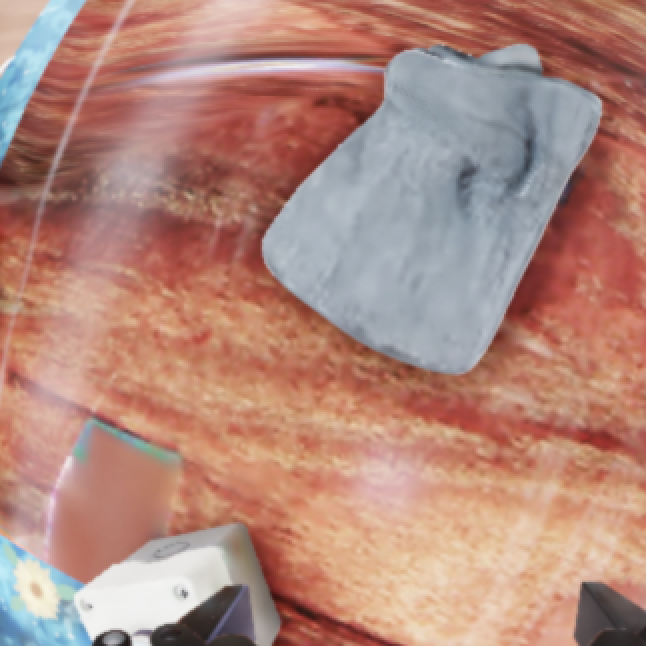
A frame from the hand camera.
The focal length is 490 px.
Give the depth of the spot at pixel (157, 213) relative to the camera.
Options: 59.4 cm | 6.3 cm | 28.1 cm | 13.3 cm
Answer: 28.1 cm
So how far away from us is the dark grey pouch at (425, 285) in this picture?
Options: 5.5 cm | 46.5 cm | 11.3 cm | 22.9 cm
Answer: 22.9 cm
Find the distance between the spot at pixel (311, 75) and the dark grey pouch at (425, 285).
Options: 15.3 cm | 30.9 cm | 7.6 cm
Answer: 15.3 cm
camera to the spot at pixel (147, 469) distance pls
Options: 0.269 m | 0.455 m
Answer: 0.269 m
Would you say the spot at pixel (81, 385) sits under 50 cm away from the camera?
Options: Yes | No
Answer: Yes
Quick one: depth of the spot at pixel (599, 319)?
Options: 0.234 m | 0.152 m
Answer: 0.234 m
